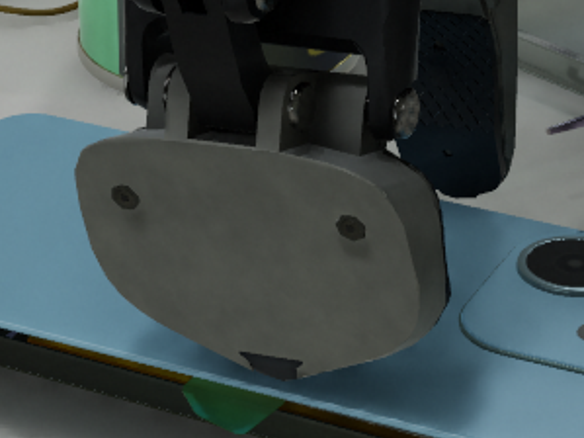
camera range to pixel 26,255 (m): 0.52
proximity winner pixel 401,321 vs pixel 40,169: pixel 401,321
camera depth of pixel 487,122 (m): 0.52
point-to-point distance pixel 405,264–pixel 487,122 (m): 0.08
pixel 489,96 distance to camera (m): 0.52
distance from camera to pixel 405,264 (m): 0.45
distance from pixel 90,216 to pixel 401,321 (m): 0.05
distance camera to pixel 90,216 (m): 0.47
